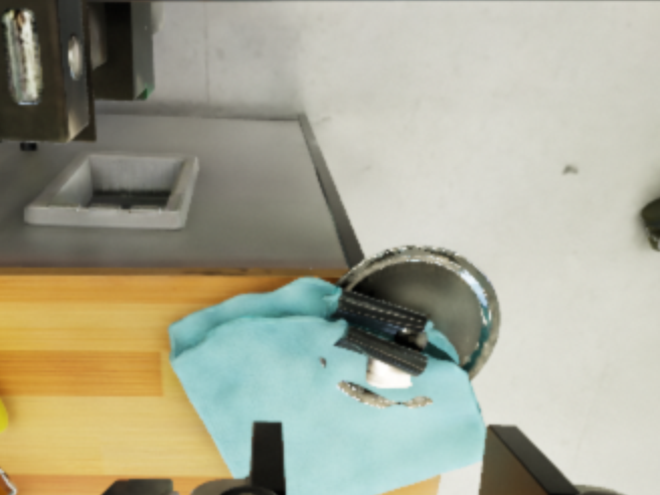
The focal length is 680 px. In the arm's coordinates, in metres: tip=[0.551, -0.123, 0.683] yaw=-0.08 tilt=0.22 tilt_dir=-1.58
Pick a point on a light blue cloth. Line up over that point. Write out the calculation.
Light blue cloth: at (270, 359)
Going straight down, the gripper lands at: (274, 69)
Error right in the picture ~ -0.020 m
Error up in the picture ~ -0.084 m
Picture right, in the arm's axes = (cos(yaw), sin(yaw)) = (cos(-0.08), sin(-0.08)) = (0.997, -0.080)
Picture up, in the arm's axes = (-sin(yaw), cos(yaw)) = (0.080, 0.997)
Move = error right * picture right + error up * picture up = -0.020 * (0.997, -0.080) + (-0.084) * (0.080, 0.997) = (-0.027, -0.082) m
Goal = tip + move = (0.551, -0.123) + (-0.027, -0.082) = (0.524, -0.205) m
Distance to move = sqrt((-0.027)**2 + (-0.082)**2) = 0.086 m
Lined up before moving (within 0.02 m)? 0.086 >= 0.02, so no
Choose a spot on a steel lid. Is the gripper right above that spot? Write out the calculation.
Steel lid: at (457, 316)
Going straight down, the gripper lands at: (274, 69)
Error right in the picture ~ 0.080 m
Error up in the picture ~ -0.058 m
Picture right, in the arm's axes = (cos(yaw), sin(yaw)) = (cos(-0.08), sin(-0.08)) = (0.997, -0.080)
Picture up, in the arm's axes = (-sin(yaw), cos(yaw)) = (0.080, 0.997)
Move = error right * picture right + error up * picture up = 0.080 * (0.997, -0.080) + (-0.058) * (0.080, 0.997) = (0.075, -0.064) m
Goal = tip + move = (0.551, -0.123) + (0.075, -0.064) = (0.626, -0.187) m
Distance to move = sqrt(0.075**2 + (-0.064)**2) = 0.099 m
Lined up (within 0.02 m)? 0.099 >= 0.02, so no
